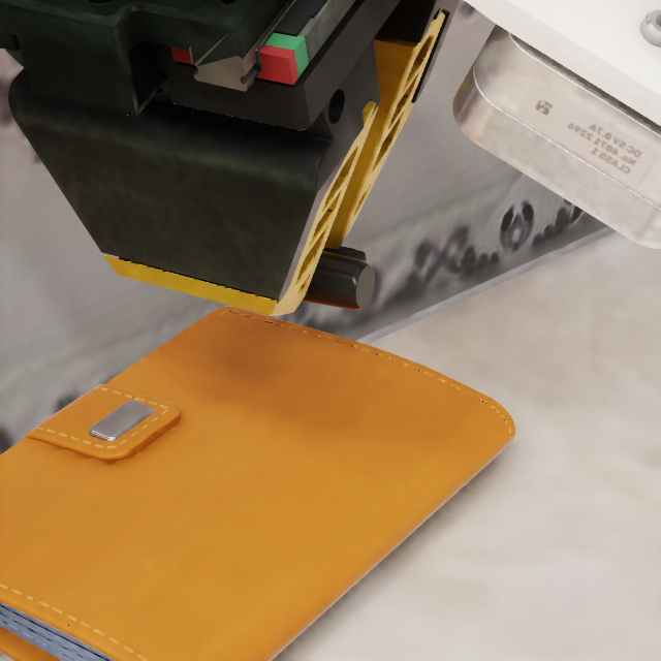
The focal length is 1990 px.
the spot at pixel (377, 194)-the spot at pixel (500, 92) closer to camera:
spot at pixel (500, 92)
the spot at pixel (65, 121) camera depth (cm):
33.9
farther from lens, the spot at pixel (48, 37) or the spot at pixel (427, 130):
spot at pixel (427, 130)
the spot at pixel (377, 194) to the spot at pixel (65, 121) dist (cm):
20.0
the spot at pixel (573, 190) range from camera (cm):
30.2
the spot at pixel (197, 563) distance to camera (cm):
35.7
